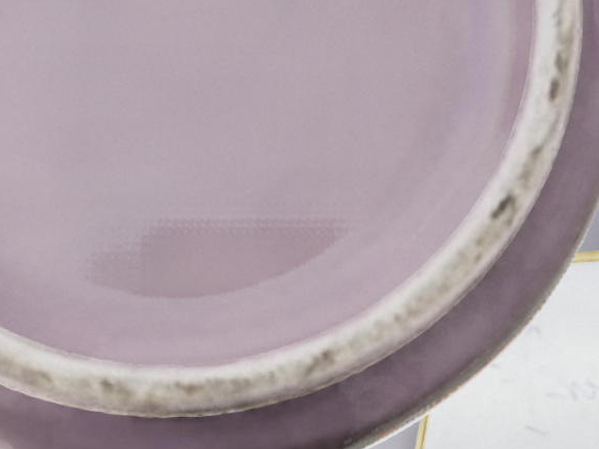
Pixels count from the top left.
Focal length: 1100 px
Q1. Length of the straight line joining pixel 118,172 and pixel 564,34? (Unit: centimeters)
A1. I'd say 4 centimetres.

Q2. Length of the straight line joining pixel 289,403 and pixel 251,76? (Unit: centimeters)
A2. I'd say 3 centimetres.

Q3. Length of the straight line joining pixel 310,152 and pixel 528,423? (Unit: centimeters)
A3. I'd say 61 centimetres.

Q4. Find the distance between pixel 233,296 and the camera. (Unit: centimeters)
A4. About 9 centimetres from the camera.

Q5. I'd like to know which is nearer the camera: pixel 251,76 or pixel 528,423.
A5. Pixel 251,76 is nearer.

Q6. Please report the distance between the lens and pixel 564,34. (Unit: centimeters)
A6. About 9 centimetres.

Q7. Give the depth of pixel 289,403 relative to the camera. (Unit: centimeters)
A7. The camera is 9 centimetres from pixel 289,403.

